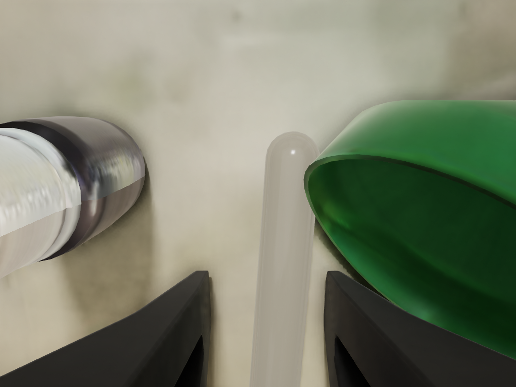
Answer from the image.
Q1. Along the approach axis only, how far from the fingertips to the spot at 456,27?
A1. 16 millimetres.

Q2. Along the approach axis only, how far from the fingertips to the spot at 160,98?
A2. 12 millimetres.

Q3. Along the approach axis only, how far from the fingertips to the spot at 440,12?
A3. 16 millimetres.

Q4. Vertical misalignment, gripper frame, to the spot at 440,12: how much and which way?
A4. Up by 58 millimetres.

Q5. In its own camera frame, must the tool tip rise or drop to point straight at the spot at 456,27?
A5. Up.

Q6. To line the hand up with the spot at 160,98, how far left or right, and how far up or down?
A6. Left by 22 millimetres / up by 41 millimetres.

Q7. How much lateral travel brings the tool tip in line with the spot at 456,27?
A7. Right by 38 millimetres.

